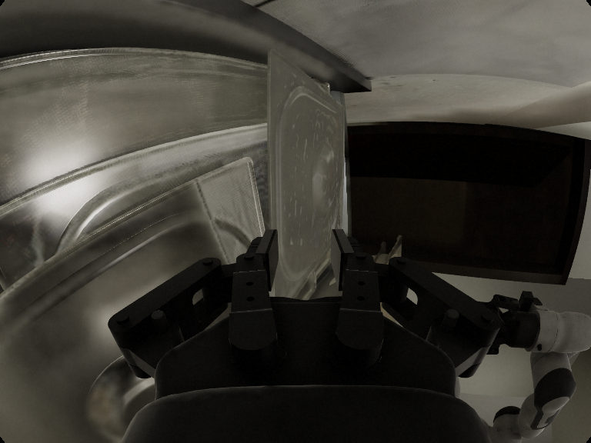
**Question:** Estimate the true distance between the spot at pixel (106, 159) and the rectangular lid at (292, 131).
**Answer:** Around 167 millimetres.

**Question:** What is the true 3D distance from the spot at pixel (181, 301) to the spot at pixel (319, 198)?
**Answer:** It comes to 255 millimetres.

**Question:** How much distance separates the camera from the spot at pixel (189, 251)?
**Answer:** 154 millimetres or so.

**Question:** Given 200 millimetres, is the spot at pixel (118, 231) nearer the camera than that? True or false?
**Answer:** true

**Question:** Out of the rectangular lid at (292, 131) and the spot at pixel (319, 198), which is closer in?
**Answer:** It's the rectangular lid at (292, 131).

